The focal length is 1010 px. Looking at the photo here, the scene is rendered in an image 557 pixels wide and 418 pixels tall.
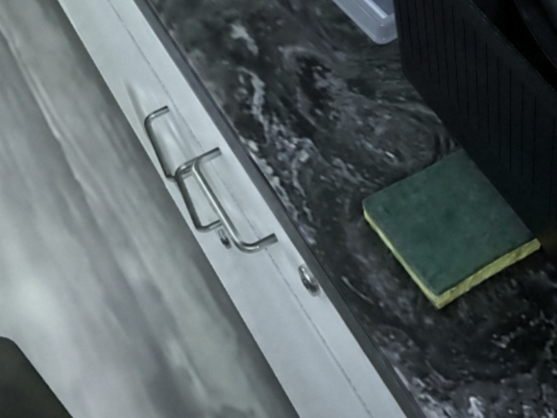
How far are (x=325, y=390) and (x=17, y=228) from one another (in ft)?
3.267

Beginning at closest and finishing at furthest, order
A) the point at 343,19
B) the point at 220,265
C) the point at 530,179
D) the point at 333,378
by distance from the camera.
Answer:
the point at 530,179 < the point at 343,19 < the point at 333,378 < the point at 220,265

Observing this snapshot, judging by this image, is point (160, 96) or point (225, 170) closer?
point (225, 170)

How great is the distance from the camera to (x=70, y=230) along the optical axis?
1.768m

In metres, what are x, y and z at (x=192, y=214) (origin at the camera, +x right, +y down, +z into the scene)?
(-0.087, 0.006, 1.031)

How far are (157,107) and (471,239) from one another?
2.102ft

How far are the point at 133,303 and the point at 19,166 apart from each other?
400 mm

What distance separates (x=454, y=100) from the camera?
0.536m

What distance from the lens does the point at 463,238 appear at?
0.551m

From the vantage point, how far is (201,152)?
0.947 metres

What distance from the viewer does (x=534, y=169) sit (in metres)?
0.477

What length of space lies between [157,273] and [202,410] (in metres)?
0.271

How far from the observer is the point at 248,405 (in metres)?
1.506

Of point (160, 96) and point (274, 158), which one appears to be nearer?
point (274, 158)

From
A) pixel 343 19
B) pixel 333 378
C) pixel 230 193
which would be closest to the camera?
pixel 343 19

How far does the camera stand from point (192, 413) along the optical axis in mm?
1515

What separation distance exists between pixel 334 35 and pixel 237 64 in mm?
69

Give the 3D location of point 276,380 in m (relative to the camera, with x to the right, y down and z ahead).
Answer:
(-0.004, 0.258, 1.524)

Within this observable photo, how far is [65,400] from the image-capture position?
1567mm

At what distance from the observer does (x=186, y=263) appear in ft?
5.519

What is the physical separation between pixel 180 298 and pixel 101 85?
0.536 metres

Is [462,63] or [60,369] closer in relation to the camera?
[462,63]

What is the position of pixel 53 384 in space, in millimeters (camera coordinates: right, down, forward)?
(-349, 273, 1588)
